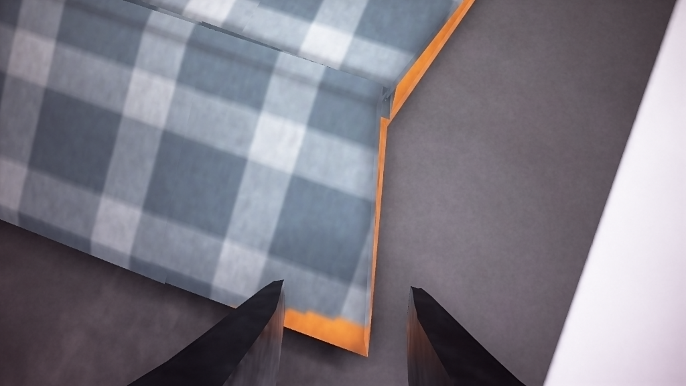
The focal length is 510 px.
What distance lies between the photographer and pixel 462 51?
18.5cm

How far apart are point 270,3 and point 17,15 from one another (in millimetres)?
76

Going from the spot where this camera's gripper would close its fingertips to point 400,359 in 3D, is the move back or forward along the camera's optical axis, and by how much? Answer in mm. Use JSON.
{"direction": "forward", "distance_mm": 40}

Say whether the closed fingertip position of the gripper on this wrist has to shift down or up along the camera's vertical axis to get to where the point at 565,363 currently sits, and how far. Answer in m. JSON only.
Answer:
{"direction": "down", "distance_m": 0.025}

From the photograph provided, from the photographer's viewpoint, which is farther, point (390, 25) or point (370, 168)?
point (390, 25)

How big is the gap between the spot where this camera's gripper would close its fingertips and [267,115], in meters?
0.06

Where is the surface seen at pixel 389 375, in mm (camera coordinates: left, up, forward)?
(-15, -58, 161)

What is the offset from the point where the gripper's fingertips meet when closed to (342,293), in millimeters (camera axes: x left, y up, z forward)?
(1, -1, 28)

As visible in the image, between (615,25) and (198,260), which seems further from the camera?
(615,25)

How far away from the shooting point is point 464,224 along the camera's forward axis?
17.1 cm

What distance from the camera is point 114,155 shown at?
15.3cm

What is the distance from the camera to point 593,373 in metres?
0.16

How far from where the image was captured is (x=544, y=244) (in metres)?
0.17

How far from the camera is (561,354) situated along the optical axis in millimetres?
160

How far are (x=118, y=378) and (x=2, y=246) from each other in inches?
2.42

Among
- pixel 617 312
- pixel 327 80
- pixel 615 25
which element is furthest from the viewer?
pixel 615 25

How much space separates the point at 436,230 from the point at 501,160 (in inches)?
1.33

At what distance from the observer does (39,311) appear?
167 mm

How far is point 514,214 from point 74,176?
0.466 ft

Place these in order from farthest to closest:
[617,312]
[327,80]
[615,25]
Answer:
[615,25] → [617,312] → [327,80]

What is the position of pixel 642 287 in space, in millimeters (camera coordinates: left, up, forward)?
(-97, -31, 164)

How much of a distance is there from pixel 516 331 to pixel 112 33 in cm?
15.5

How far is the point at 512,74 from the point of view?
0.600 ft

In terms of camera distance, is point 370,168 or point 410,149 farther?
point 410,149

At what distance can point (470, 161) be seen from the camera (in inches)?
6.92

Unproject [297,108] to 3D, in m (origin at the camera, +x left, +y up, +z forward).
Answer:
(0.013, 0.024, 0.143)

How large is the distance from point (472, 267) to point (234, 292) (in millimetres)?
78
